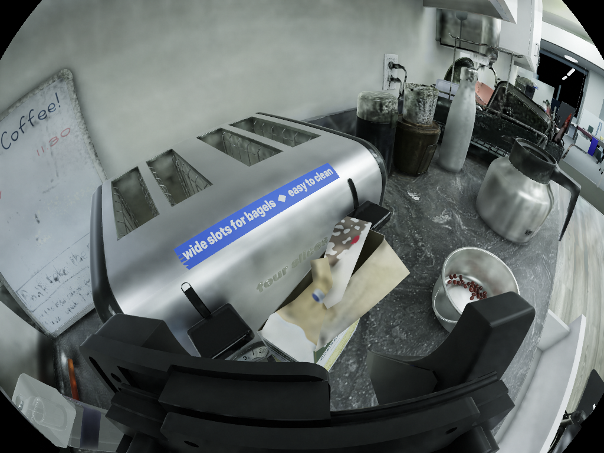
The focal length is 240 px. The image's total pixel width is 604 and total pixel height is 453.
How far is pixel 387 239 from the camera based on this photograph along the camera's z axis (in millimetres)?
365

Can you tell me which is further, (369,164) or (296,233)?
(369,164)

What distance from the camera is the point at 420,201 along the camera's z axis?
0.43 metres

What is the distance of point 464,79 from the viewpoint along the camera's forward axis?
0.36 metres

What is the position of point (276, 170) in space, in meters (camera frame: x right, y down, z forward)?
(-0.019, -0.042, 0.172)

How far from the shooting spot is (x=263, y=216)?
14.6 cm

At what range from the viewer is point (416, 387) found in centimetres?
6.6

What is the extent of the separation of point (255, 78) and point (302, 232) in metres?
0.37

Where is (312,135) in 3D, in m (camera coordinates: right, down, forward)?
(0.011, -0.091, 0.226)

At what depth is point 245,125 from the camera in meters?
0.29

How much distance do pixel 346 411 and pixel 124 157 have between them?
44.0cm

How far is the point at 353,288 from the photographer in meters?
0.12

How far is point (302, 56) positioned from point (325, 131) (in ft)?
1.03

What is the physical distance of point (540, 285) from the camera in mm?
254

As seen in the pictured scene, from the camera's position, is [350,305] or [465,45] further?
[465,45]

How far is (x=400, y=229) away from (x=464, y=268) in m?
0.13

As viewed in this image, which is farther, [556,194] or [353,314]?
[556,194]
